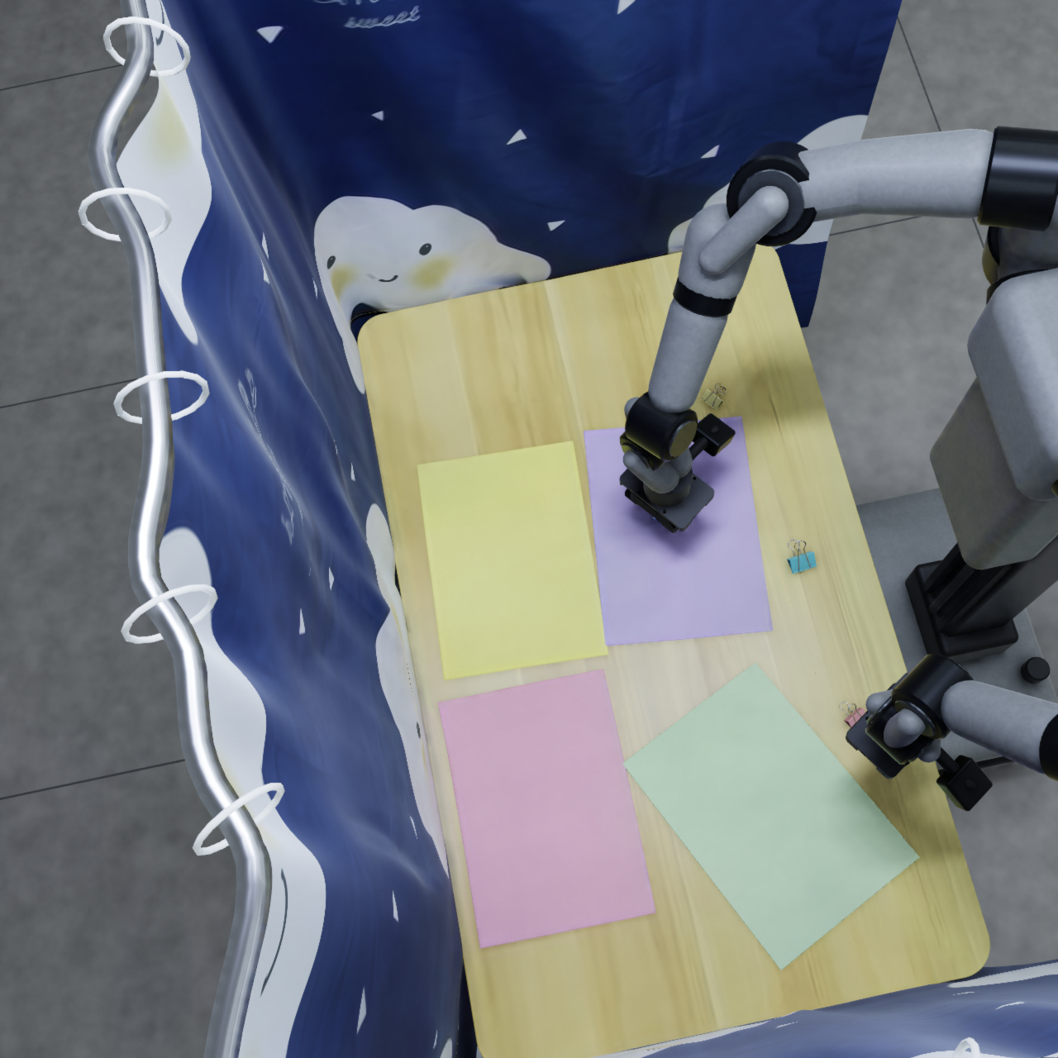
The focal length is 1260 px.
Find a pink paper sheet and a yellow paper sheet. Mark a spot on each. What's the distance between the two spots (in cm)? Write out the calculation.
Pink paper sheet: at (566, 745), depth ≈ 154.8 cm
Yellow paper sheet: at (507, 554), depth ≈ 163.4 cm
Difference in the image plane ≈ 24.6 cm
Depth difference = 163.4 − 154.8 = 8.6 cm
Straight-line distance = √(difference in the image plane² + depth difference²) = √(24.6² + 8.6²) = 26.1 cm
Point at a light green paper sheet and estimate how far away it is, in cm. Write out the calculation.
Location: (807, 831)
Opposite edges: (689, 712), (850, 914)
Apparent size = √((850 − 689)² + (914 − 712)²) = 258 px
True size ≈ 29.6 cm
Depth = focal length × true size / apparent size = 1260 × 29.6 / 258 = 144.6 cm
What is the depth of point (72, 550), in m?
2.47
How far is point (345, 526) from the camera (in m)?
1.27
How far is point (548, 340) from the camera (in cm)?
173.5
